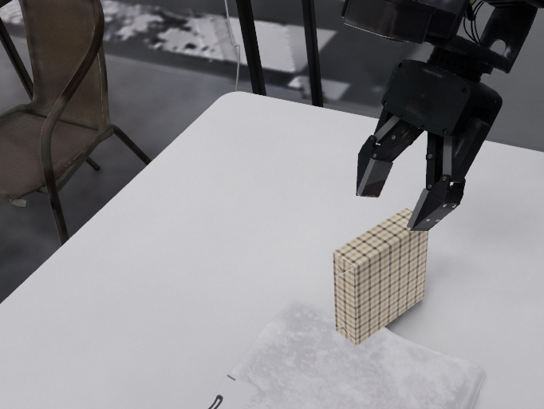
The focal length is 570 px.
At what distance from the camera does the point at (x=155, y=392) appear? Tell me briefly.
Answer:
Around 22.5 inches.
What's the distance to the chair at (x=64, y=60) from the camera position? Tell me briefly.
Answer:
It's about 67.5 inches away.
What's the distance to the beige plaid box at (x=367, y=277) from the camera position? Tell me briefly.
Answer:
Somewhere near 20.3 inches.
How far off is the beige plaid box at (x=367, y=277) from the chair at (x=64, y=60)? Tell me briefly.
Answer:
It comes to 58.3 inches.
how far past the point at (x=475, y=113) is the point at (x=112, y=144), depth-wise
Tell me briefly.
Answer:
It's 71.8 inches deeper.
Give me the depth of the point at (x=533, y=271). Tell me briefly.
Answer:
About 24.0 inches from the camera.
